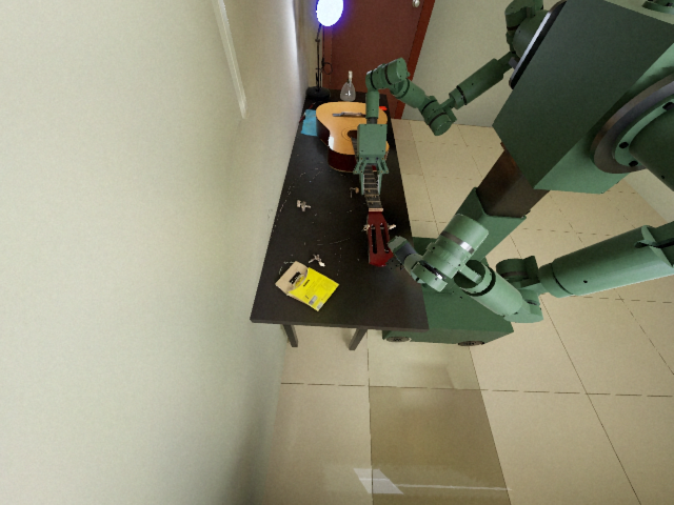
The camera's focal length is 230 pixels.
| which farther the yellow string packet seen at (x=308, y=285) vs the black lamp seen at (x=333, y=9) | The black lamp |
| 3D dist the black lamp seen at (x=333, y=9) to the yellow string packet seen at (x=308, y=285) | 120 cm |
| est. distance the point at (x=113, y=320) to the point at (x=286, y=258) | 53 cm |
| distance from camera to the point at (x=113, y=320) | 23 cm |
| camera range to the point at (x=286, y=258) | 76 cm |
| estimated 3D distance, the point at (x=93, y=492) to the point at (x=652, y=444) | 216 cm |
